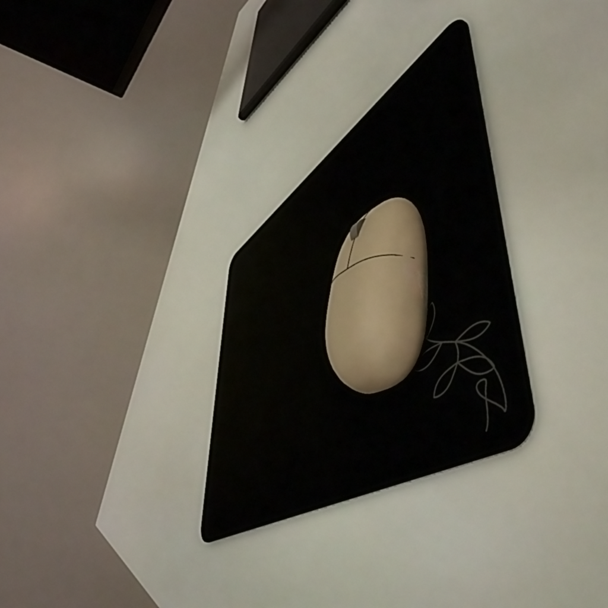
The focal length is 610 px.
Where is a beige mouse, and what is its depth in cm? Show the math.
Pixel: (371, 257)
Endpoints: (369, 393), (387, 200)
Span in the image = √((387 − 369)² + (393 − 200)²) = 194 px
Actual span ≈ 10.0 cm
Depth = focal length × actual span / span in the image = 610 × 10.0 / 194 = 31.4 cm
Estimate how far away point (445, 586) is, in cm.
23.9
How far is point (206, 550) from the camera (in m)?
0.43
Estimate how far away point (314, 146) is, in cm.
48.2
